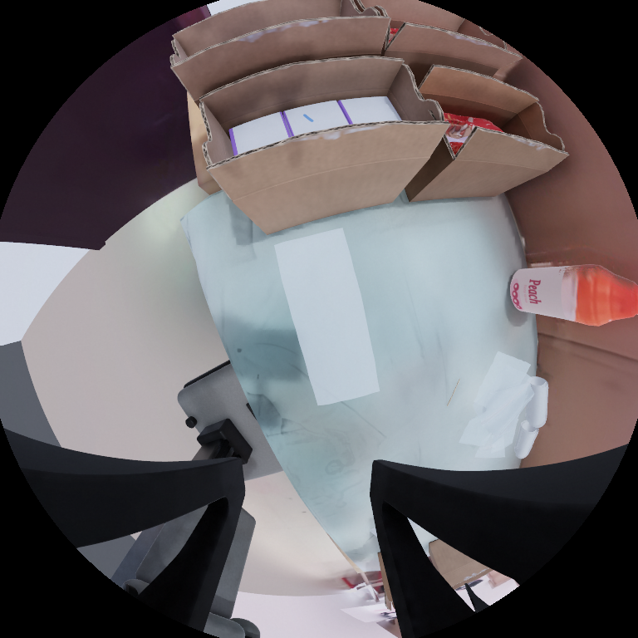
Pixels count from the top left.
depth reading for the point at [489, 152] (m) = 0.149
the small white roll located at [537, 413] depth beyond the brown box located at [318, 192] (m) = 0.092
the brown box located at [318, 192] distance from the small white roll located at [537, 413] (m) = 0.594
